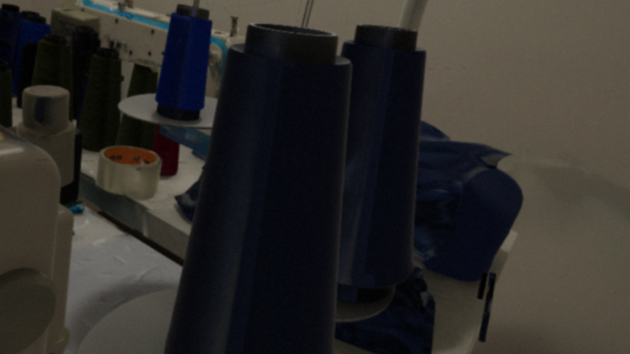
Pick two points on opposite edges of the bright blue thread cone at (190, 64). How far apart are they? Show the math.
True span ≈ 4.7 cm
Opposite edges: (162, 59), (207, 67)
Span in the image = √((207 − 162)² + (67 − 59)²) = 46 px
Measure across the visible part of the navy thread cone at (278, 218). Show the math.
True span ≈ 6.0 cm
Opposite edges: (193, 214), (340, 222)
Span in the image = √((340 − 193)² + (222 − 214)²) = 147 px
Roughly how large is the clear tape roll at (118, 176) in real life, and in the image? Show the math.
True span ≈ 8.9 cm
Opposite edges: (97, 168), (159, 176)
Span in the image = √((159 − 97)² + (176 − 168)²) = 63 px
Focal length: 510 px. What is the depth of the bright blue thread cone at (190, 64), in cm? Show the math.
Depth = focal length × true span ÷ span in the image = 510 × 4.7 ÷ 46 = 52.1 cm
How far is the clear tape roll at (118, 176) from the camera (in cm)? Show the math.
Depth = focal length × true span ÷ span in the image = 510 × 8.9 ÷ 63 = 72.0 cm
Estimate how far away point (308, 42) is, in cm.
18.2
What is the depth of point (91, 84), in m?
0.85
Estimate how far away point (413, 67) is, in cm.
28.6
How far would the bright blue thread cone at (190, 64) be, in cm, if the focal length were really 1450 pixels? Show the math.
Depth = focal length × true span ÷ span in the image = 1450 × 4.7 ÷ 46 = 148.2 cm
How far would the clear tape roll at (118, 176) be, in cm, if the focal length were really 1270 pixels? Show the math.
Depth = focal length × true span ÷ span in the image = 1270 × 8.9 ÷ 63 = 179.4 cm
